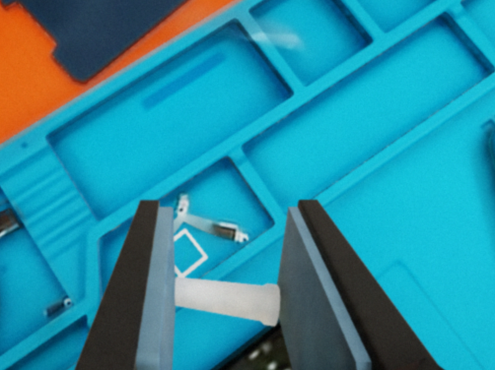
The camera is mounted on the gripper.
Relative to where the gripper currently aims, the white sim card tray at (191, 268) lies 0.8 centimeters left and 3.7 centimeters down.
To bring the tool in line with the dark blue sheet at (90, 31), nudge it left.
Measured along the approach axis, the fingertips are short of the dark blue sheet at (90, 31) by 9.9 centimeters.
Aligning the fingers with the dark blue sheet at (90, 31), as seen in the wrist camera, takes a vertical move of 3.9 centimeters up.
